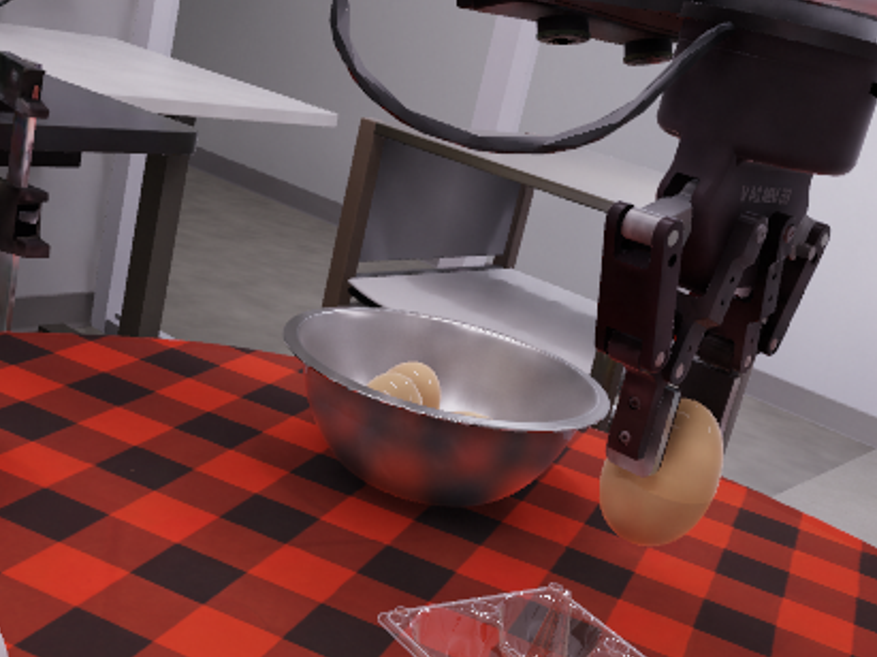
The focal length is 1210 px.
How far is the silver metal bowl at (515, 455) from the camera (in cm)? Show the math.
Actual size ≈ 15.4 cm
Edges: (305, 381), (569, 440)
Apparent size = √((569 − 305)² + (440 − 381)²) = 271 px
Depth = focal length × actual size ÷ apparent size = 1210 × 15.4 ÷ 271 = 68.8 cm
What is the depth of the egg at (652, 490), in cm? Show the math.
Actual size ≈ 5.6 cm
Edges: (610, 525), (720, 436)
Apparent size = √((720 − 610)² + (525 − 436)²) = 141 px
Depth = focal length × actual size ÷ apparent size = 1210 × 5.6 ÷ 141 = 48.1 cm
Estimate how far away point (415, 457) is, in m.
0.663
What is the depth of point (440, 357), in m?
0.815
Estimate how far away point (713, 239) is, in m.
0.434
